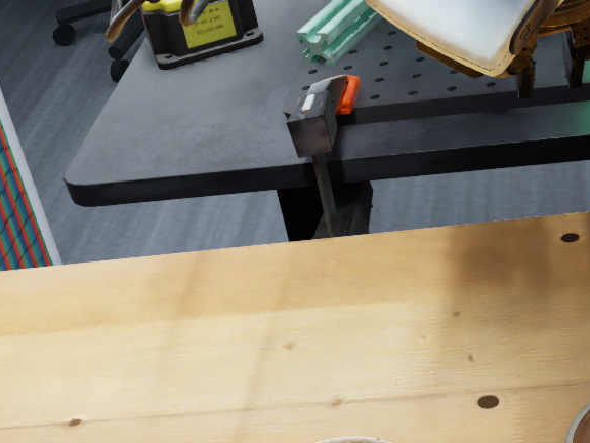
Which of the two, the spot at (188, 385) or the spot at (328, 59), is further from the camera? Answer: the spot at (328, 59)
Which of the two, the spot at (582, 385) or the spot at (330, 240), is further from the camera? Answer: the spot at (330, 240)
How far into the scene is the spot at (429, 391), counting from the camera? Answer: 59.8 cm
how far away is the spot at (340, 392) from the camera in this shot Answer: 61.1 cm
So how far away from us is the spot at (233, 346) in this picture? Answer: 66.0 cm
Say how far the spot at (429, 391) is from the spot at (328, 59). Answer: 38.3 cm
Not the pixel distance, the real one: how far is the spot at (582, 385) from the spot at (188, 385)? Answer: 18.7 cm
